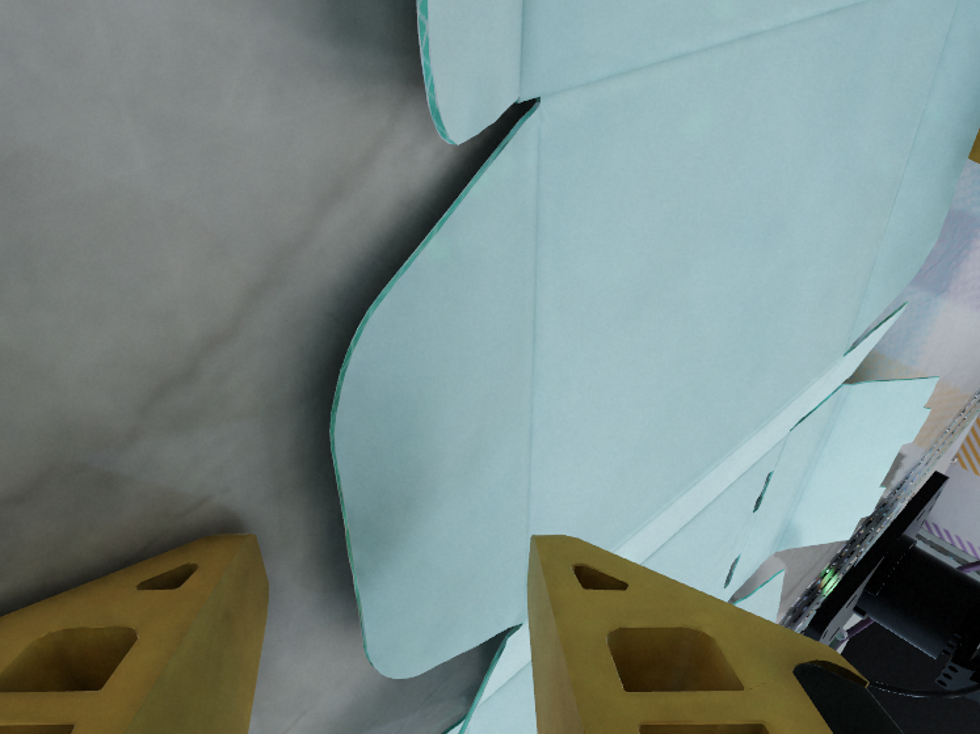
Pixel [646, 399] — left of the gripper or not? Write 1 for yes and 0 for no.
0
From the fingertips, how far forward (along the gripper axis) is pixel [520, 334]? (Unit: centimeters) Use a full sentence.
The along-axis distance from the fingertips to pixel [520, 334] works out to 3 centimeters.
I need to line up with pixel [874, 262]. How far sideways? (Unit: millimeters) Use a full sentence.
The arm's lateral step to align the jaws with pixel [874, 262] is 122 millimeters right.
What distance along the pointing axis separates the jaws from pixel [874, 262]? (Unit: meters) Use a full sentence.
Along the tool axis, pixel [874, 262] sits beyond the tool tip by 0.12 meters.
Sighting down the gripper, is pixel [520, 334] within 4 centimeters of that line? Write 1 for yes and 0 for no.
1
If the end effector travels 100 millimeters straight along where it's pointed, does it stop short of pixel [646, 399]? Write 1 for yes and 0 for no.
0
